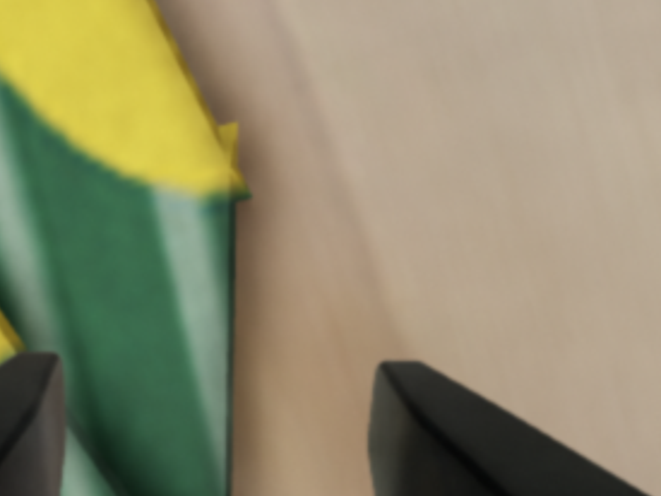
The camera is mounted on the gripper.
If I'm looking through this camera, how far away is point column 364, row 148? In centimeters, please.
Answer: 14.5
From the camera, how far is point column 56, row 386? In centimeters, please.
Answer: 7.8
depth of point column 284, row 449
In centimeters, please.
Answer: 14.8
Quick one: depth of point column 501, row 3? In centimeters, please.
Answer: 14.7
